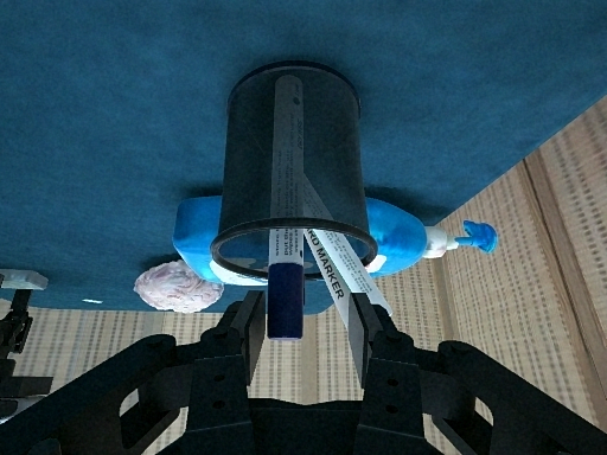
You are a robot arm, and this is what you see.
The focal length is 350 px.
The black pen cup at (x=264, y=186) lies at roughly 158 millimeters from the camera.
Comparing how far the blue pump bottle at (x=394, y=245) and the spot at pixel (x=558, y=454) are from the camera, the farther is the blue pump bottle at (x=394, y=245).
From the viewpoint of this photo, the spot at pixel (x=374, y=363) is 87 millimeters away.
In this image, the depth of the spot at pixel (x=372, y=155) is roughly 268 millimeters.
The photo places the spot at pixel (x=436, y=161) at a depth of 276 millimeters.
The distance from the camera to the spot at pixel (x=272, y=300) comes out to 144 millimeters.
